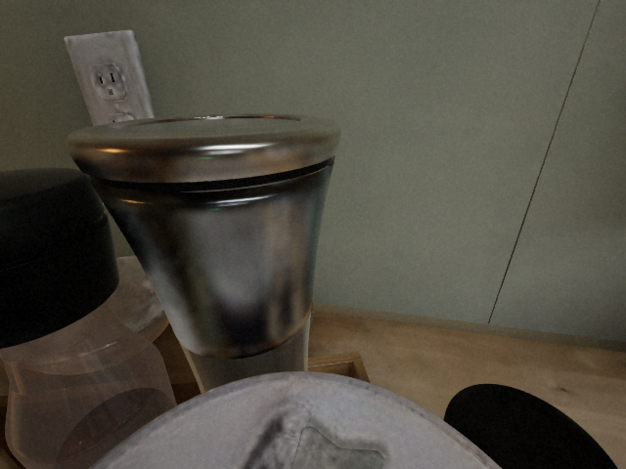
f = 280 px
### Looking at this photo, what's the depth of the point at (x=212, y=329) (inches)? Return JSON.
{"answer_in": 2.9}

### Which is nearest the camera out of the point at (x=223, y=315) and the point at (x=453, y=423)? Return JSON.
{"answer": "point at (x=223, y=315)"}

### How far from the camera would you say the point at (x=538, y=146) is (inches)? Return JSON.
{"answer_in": 8.1}

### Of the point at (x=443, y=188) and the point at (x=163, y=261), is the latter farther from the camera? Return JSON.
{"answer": false}

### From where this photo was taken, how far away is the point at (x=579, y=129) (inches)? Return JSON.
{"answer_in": 7.7}

